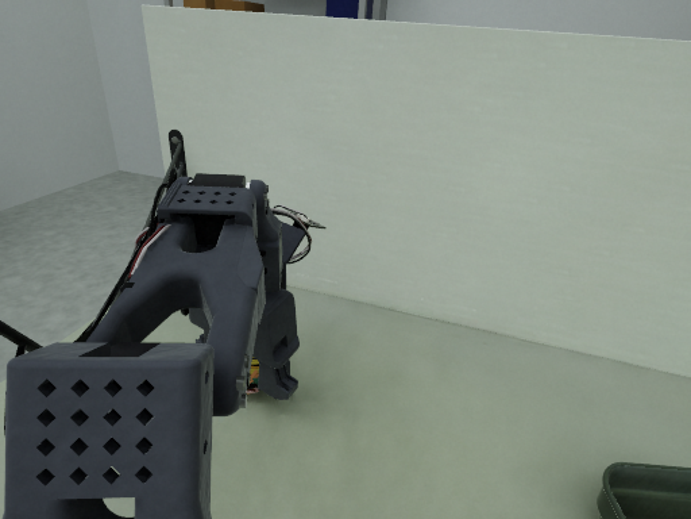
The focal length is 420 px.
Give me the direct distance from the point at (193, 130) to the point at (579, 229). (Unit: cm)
42.0 centimeters.
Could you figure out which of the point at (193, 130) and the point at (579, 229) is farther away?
The point at (193, 130).
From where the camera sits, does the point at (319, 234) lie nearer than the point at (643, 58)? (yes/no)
No.
